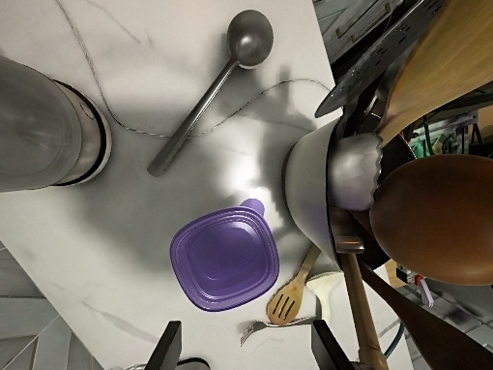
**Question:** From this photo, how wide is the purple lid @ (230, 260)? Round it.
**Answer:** 17cm

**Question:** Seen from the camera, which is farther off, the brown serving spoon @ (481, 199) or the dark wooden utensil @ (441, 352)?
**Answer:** the dark wooden utensil

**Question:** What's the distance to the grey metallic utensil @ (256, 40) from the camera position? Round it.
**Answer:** 29cm

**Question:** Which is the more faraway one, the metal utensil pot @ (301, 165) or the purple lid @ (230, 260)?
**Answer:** the purple lid

